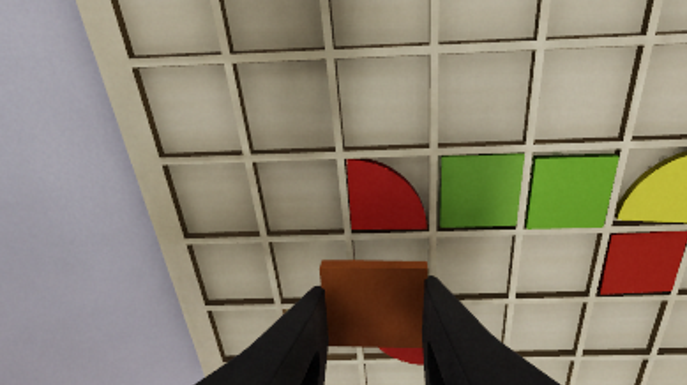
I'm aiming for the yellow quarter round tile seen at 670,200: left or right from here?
right
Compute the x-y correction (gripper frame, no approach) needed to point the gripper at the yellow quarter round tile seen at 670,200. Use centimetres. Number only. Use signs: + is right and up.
(9.0, 1.1)
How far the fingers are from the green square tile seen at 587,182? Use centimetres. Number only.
7.5
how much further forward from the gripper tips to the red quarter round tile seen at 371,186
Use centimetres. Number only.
3.6
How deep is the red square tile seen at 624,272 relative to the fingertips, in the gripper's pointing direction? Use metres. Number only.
0.034
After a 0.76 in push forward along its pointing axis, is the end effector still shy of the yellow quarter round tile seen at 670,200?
Yes
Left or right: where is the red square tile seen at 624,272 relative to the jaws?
right
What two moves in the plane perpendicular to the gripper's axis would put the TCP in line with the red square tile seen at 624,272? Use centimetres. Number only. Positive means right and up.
(8.4, -1.8)
